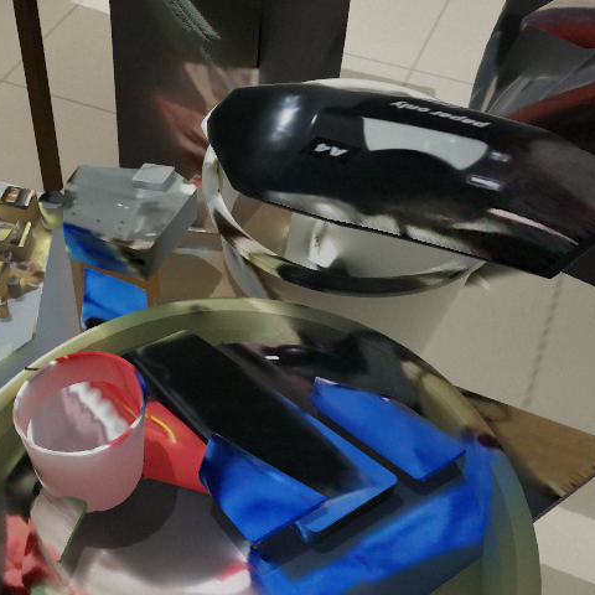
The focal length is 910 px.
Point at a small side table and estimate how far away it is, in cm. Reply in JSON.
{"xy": [37, 91], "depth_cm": 114.2}
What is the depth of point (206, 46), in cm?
108.5
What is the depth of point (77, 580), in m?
0.673
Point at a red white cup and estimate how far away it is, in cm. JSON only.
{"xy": [48, 410], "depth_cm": 73.7}
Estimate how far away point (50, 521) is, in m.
0.674
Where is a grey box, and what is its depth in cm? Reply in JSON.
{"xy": [96, 202], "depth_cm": 86.8}
